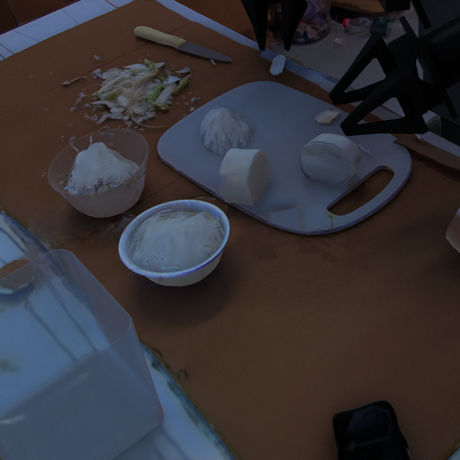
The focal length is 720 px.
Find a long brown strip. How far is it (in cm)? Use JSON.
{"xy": [459, 163], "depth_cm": 83.5}
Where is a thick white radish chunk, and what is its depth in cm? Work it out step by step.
Position in the image: (326, 159)
Endpoints: (300, 151), (360, 165)
Span in the image = sqrt((360 - 300)^2 + (165 - 151)^2) = 62 px
Actual span ≈ 7.1 cm
Distance from the camera = focal length * actual span / span in the image = 720 * 7.1 / 62 = 82.5 cm
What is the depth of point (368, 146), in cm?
88.5
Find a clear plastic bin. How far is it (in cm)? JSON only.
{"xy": [81, 379], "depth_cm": 53.7}
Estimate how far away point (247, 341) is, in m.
0.695
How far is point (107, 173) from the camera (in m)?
0.818
